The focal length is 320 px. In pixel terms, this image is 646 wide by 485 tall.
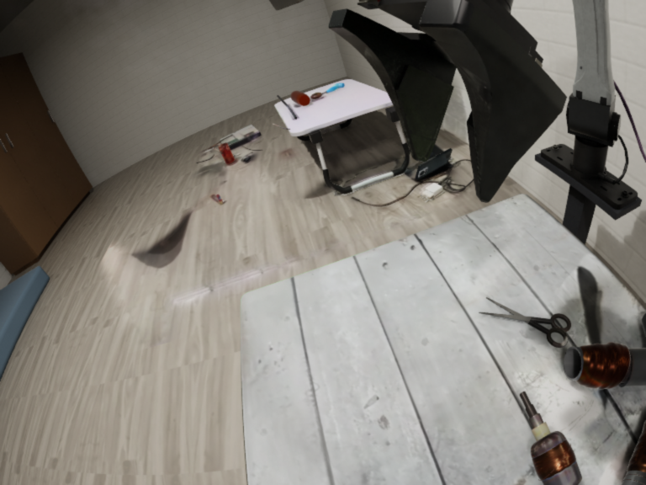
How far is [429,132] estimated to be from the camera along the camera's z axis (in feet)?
0.710

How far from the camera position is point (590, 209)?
437 mm

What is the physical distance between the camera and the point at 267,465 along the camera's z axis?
0.855ft

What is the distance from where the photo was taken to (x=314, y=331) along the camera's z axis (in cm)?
37.7

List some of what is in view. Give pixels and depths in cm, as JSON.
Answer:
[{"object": "black flat slab", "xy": [441, 157], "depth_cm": 105.8}, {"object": "copper wound armature", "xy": [555, 470], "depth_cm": 15.5}, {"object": "small scissors", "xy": [537, 320], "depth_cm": 28.4}]

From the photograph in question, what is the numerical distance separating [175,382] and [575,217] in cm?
97.4

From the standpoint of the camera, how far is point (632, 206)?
334 millimetres

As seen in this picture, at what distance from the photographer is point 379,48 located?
170 mm

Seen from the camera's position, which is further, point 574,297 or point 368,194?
point 368,194

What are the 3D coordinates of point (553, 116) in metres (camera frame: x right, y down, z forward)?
(0.129, -0.070, 0.138)

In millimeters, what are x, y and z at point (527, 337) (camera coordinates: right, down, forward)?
(215, 99, 280)

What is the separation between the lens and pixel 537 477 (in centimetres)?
17.7

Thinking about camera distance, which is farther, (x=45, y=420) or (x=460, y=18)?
(x=45, y=420)

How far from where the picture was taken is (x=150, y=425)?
2.073 ft

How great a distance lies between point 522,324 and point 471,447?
14.4cm

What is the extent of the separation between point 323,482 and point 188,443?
51.2 centimetres

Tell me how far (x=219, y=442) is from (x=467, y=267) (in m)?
0.595

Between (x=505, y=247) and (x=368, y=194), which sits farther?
(x=368, y=194)
